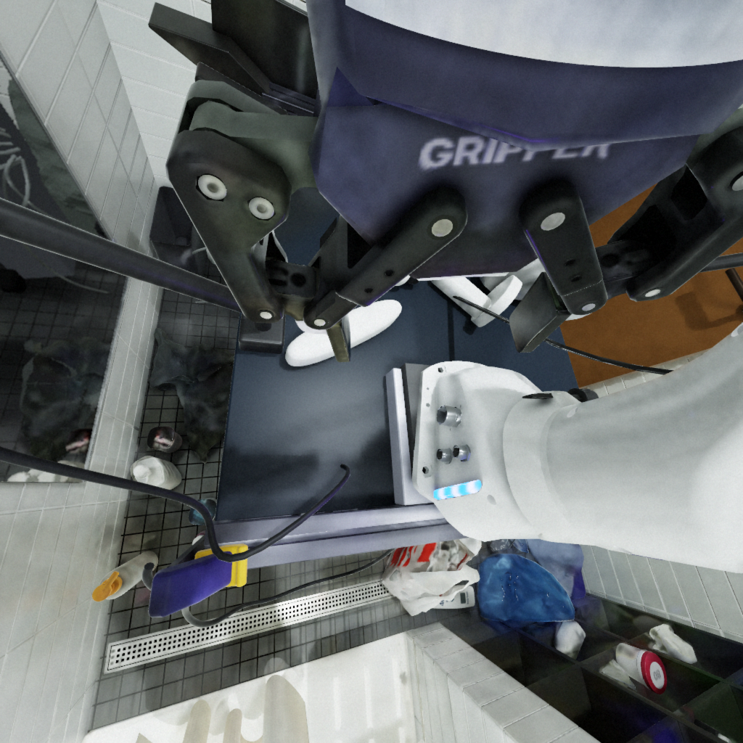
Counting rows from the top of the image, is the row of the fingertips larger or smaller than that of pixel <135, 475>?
smaller
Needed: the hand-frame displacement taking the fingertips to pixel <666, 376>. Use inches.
right by 5.8; down by 0.4; forward by 0.8
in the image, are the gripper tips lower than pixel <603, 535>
no
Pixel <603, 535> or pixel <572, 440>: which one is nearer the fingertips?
pixel <572, 440>
